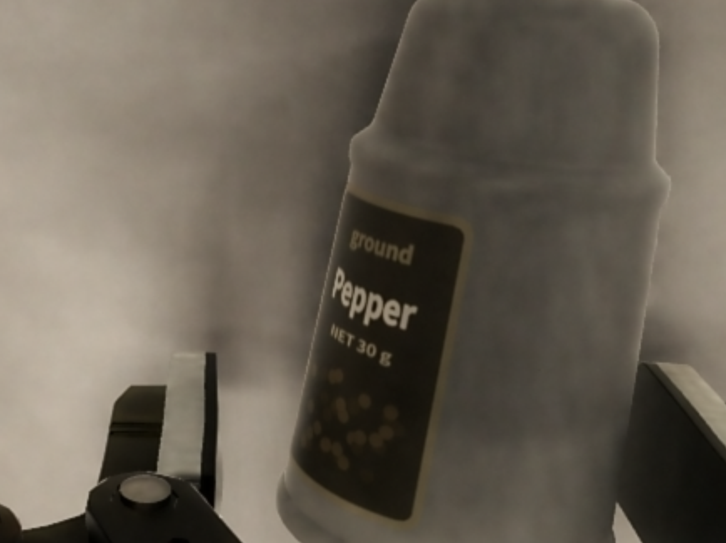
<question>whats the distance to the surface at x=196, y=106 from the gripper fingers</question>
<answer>approx. 2.1 inches</answer>
